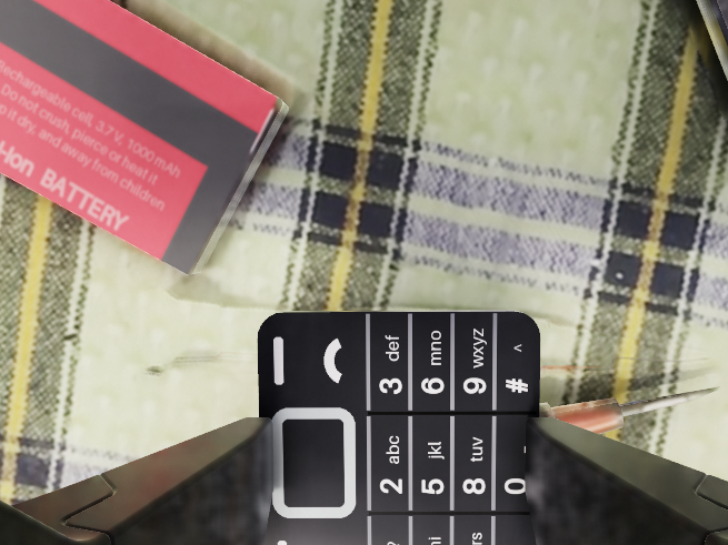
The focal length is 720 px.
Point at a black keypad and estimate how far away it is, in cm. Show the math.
Position in the image: (368, 438)
Endpoints: (273, 459), (525, 459)
Size in the image = 525 - 273 = 252 px
Actual size ≈ 3.8 cm
Distance = focal length * actual size / size in the image = 720 * 3.8 / 252 = 10.9 cm
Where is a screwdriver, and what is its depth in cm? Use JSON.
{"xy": [598, 412], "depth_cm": 15.8}
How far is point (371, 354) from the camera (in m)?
0.107
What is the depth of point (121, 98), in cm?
15.1
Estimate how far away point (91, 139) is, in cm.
15.2
